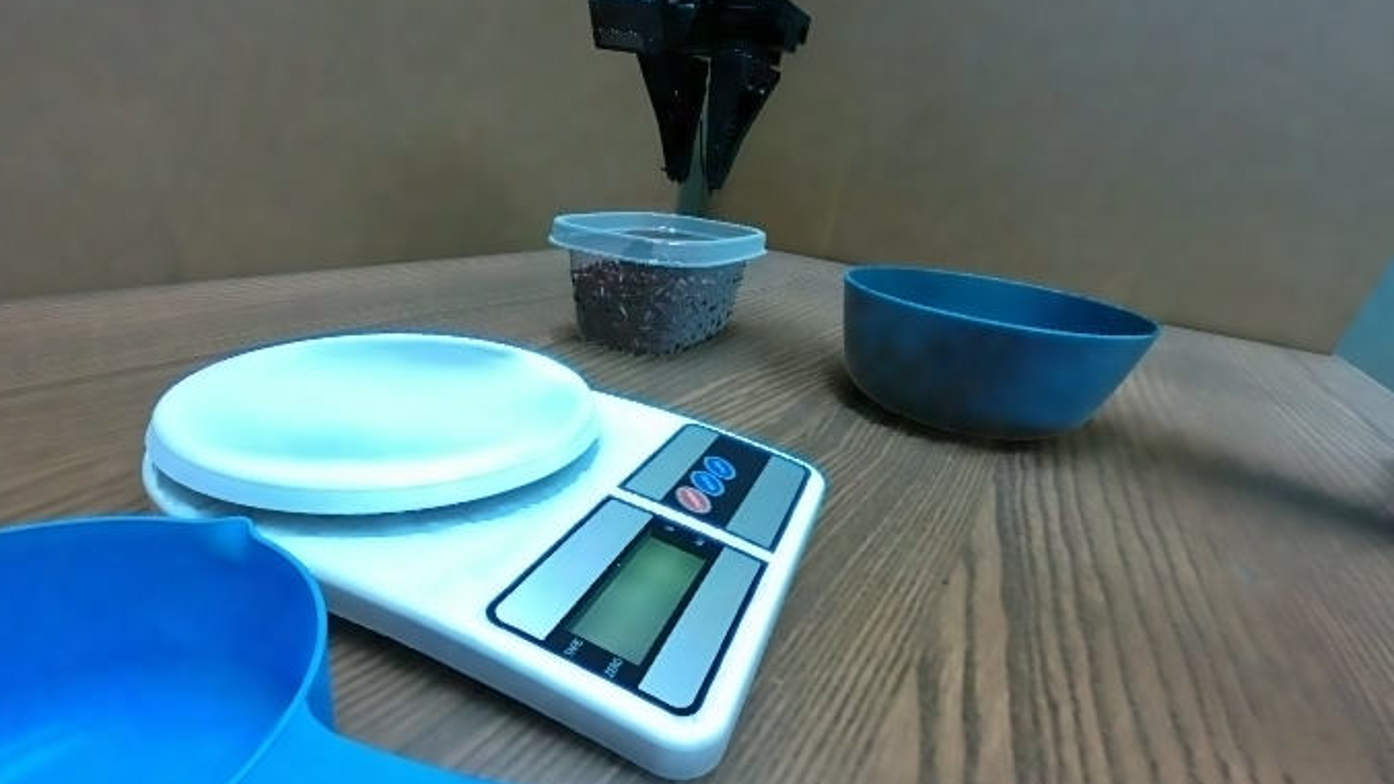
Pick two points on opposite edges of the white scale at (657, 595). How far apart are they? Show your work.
Physical size ≈ 20.0 cm
Edge pixels: (168, 390), (770, 634)
Size in pixels = √((770 − 168)² + (634 − 390)²) = 650 px
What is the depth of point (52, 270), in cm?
39.1
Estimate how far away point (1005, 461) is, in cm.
31.8
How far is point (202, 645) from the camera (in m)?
0.134
